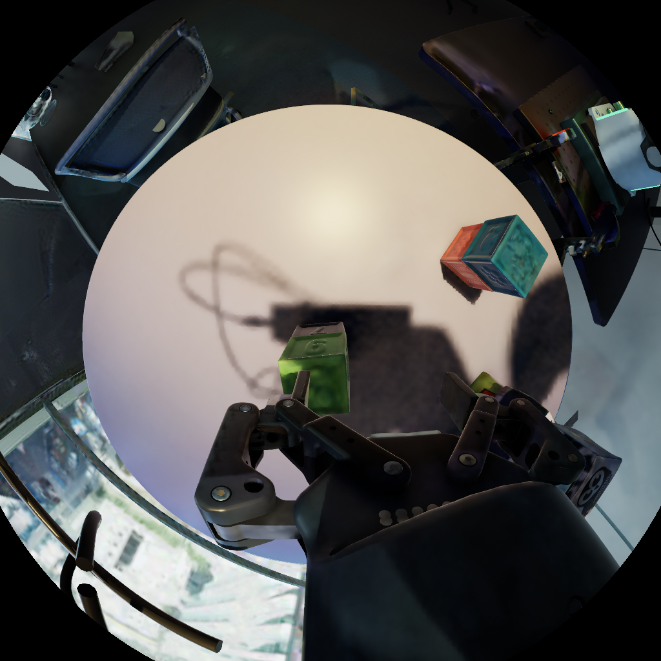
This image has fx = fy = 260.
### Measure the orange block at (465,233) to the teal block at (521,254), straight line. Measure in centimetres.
about 9.5 centimeters

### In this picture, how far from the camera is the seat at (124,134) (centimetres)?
about 35.9 centimeters

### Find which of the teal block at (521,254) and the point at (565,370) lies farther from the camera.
the point at (565,370)

